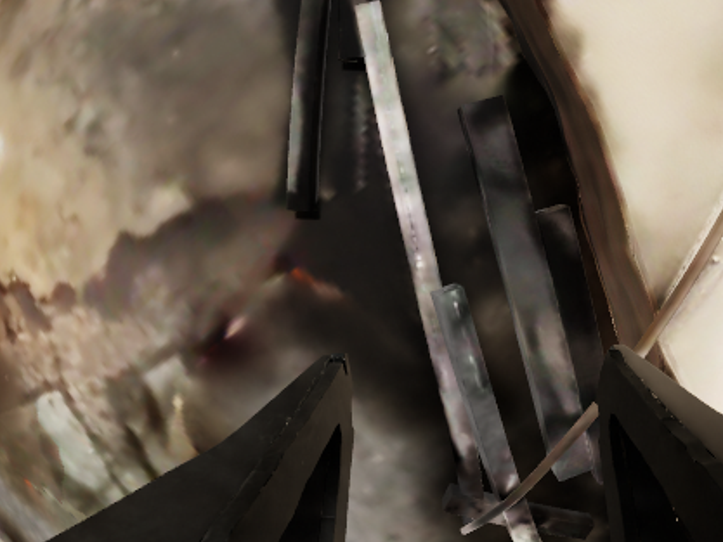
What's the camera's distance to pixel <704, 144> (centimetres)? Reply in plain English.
The camera is separated from pixel <704, 144> by 14.9 cm.
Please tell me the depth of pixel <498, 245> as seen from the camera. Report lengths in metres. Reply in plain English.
From the lens, pixel <498, 245> is about 0.286 m away.
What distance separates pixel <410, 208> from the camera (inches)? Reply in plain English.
From where the picture was taken, pixel <410, 208> is about 11.5 in away.
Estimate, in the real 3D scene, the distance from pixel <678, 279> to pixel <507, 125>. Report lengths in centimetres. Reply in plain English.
Taking depth into account, pixel <678, 279> and pixel <507, 125> are 14.5 cm apart.
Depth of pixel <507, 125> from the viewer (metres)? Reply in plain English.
The distance between the lens and pixel <507, 125> is 0.270 m.
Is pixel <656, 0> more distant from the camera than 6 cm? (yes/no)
Yes.
